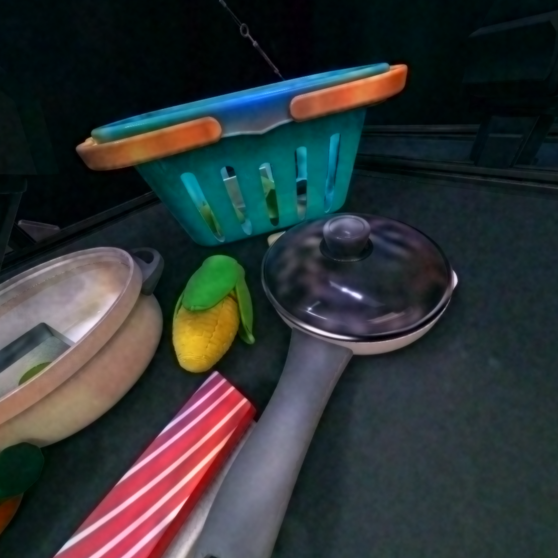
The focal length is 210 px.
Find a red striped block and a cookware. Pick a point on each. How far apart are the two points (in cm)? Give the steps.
Red striped block: at (128, 513), depth ≈ 7.1 cm
Cookware: at (356, 258), depth ≈ 12.6 cm
Offset in the image plane ≈ 12.7 cm
Depth offset = 12.6 − 7.1 = 5.5 cm
Straight-line distance = √(offset in the image plane² + depth offset²) = √(12.7² + 5.5²) = 13.8 cm
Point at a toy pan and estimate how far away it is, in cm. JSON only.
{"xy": [238, 518], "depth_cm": 6.1}
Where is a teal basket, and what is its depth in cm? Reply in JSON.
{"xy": [180, 142], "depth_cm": 14.0}
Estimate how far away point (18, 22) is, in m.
0.24
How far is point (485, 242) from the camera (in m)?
0.18
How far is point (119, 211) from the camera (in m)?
0.34
